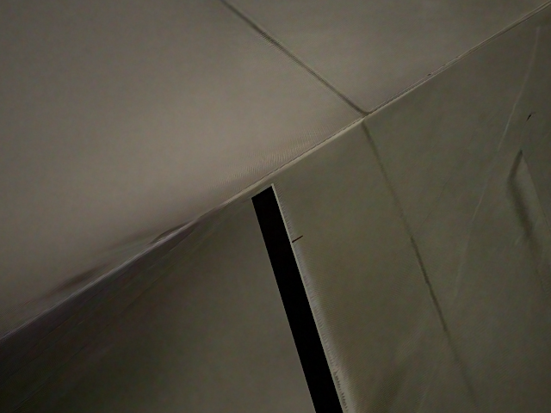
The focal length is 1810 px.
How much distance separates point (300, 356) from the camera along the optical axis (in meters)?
2.312

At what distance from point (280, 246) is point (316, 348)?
16.6 cm

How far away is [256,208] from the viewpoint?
2.448 m

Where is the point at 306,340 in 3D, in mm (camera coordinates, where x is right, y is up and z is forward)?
(40, -172, 2317)

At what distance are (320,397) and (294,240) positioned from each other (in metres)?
0.234

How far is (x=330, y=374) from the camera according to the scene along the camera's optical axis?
227.6 centimetres

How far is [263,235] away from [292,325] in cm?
14.8

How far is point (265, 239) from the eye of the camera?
7.932 feet

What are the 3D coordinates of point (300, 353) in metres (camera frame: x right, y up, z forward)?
(0.032, -0.188, 2.314)

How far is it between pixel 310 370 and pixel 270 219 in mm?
236

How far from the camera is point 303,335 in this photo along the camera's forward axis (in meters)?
2.323

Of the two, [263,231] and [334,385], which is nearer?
[334,385]

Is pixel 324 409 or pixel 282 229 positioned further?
pixel 282 229

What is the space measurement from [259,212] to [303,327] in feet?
0.639

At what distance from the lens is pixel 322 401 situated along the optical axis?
2.267 meters

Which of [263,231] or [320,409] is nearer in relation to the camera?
[320,409]

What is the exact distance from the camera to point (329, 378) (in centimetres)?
227.5

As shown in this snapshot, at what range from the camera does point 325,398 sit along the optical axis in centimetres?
226.6

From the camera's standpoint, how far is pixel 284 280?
2.373 m

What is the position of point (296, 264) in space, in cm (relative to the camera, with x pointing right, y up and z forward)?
(2.8, -7.6, 237.3)

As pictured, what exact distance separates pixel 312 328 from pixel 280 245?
5.46 inches
